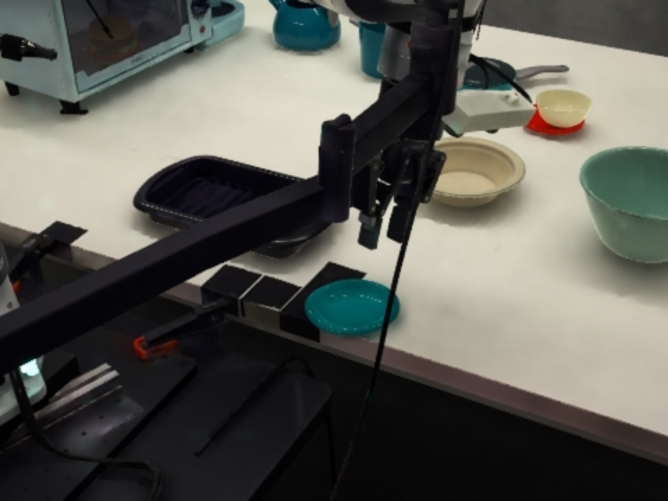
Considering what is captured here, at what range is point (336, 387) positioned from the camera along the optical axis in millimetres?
2054

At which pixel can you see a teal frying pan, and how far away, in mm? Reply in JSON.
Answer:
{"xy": [521, 77], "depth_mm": 1484}

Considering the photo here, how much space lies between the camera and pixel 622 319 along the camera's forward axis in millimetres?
999

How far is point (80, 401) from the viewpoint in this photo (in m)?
0.929

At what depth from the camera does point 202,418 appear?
3.116ft

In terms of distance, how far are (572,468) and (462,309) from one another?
0.962 m

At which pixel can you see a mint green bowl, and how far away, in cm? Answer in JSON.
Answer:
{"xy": [656, 206], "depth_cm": 114.2}

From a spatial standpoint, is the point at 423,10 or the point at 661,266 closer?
the point at 423,10

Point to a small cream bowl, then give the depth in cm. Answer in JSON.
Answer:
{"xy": [575, 109], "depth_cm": 138.1}

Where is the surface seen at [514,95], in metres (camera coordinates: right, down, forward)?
(0.179, -0.154, 0.930)

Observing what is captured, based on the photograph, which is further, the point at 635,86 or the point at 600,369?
the point at 635,86

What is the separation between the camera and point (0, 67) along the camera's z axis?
4.764 ft

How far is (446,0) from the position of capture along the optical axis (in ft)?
2.277

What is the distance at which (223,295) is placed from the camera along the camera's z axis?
1.049 m

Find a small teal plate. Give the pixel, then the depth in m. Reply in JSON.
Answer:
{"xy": [350, 302], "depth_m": 1.029}

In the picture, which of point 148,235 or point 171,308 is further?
point 171,308

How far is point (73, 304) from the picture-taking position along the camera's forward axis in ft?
1.792

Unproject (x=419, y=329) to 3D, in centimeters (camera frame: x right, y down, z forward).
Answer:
(9.0, 8.3, 99.2)

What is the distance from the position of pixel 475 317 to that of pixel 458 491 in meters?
0.891

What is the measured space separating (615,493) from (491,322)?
3.135 feet

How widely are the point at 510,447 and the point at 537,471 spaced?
7.9 centimetres
